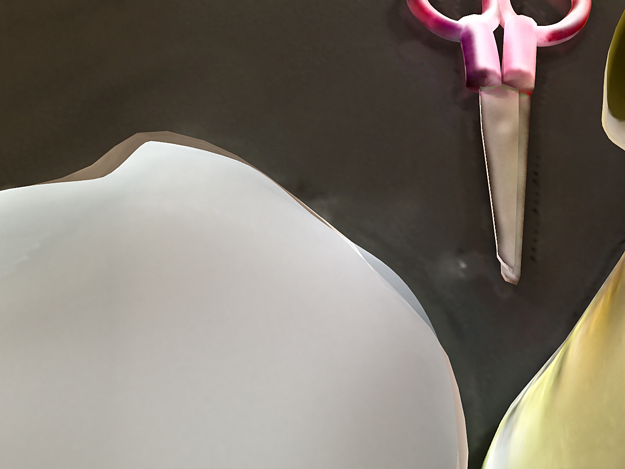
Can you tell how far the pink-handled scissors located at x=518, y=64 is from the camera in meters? around 0.299 meters
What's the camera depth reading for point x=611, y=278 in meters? around 0.164 meters
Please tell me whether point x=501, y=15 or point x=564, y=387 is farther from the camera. point x=501, y=15
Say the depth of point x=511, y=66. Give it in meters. around 0.299 meters
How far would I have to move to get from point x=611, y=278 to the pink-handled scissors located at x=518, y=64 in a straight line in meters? around 0.146 meters
